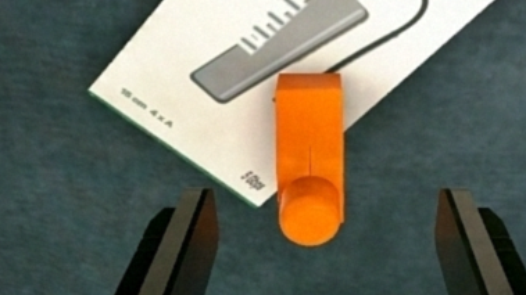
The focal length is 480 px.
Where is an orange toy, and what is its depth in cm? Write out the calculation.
Location: (306, 195)
Opposite edges: (308, 73), (311, 244)
Size in the image = sqrt((311 - 308)^2 + (244 - 73)^2) = 171 px
Actual size: about 7.9 cm
Distance = focal length * actual size / size in the image = 480 * 7.9 / 171 = 22.2 cm
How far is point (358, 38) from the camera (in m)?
0.232
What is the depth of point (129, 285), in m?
0.105
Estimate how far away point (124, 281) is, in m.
0.106
